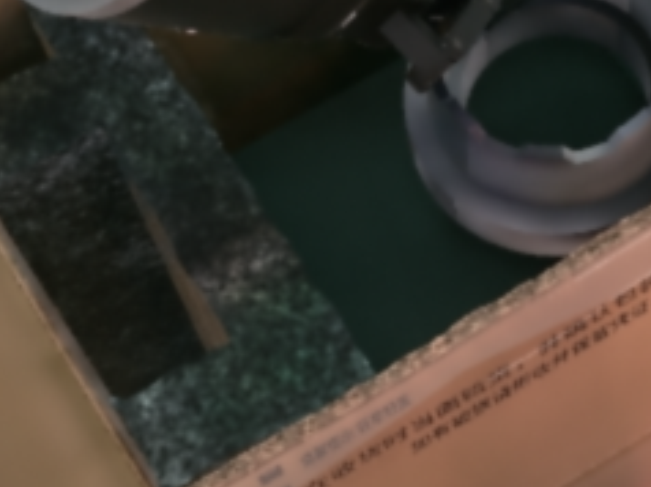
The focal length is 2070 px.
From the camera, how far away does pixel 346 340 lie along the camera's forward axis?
73.5 centimetres

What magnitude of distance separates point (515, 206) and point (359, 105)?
123 millimetres

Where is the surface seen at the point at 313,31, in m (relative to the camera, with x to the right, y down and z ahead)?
(-0.004, -0.068, 0.666)

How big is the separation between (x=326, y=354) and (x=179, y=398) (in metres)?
0.054

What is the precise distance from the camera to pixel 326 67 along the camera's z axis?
987mm

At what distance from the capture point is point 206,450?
0.725m

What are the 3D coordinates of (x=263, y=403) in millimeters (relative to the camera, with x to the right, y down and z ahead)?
(-22, 56, 729)

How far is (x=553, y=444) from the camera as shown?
659 mm

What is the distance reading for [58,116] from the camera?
2.572 feet

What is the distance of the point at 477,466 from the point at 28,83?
255mm

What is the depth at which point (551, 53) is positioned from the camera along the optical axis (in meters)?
0.881

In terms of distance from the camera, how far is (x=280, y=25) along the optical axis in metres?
0.657

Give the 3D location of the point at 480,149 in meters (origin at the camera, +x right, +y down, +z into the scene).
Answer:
(0.057, -0.035, 0.760)

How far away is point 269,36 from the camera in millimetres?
665

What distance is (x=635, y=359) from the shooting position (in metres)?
0.642
